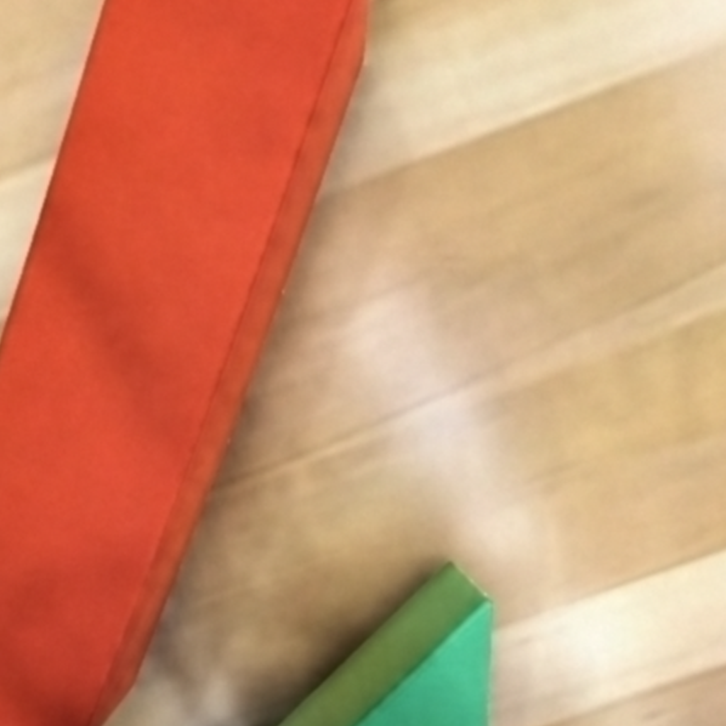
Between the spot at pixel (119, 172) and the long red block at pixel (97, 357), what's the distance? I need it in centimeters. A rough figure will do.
3 centimetres
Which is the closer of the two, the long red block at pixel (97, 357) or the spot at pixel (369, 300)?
the long red block at pixel (97, 357)
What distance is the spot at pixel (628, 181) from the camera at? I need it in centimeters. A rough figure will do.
16 centimetres
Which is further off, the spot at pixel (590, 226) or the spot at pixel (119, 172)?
the spot at pixel (590, 226)
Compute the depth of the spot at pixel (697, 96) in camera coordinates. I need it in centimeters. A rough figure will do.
16 centimetres
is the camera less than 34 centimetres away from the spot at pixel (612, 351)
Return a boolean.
true
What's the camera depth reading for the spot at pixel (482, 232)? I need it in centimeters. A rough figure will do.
15 centimetres
